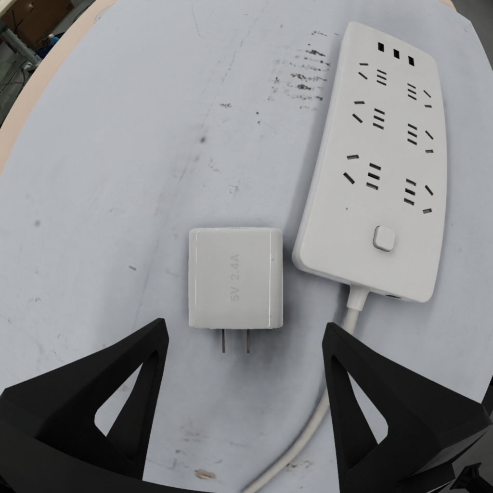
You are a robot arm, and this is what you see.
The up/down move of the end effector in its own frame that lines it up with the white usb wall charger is 0.8 inches up.
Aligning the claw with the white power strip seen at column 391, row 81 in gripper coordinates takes 4.0 inches to the right and 5.2 inches up.
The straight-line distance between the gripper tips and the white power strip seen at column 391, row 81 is 7.4 inches.
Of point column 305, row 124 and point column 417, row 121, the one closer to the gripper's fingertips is point column 305, row 124.
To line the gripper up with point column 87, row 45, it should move 7.1 inches to the left and 8.2 inches up.
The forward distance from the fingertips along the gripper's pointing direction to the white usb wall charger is 0.9 inches.
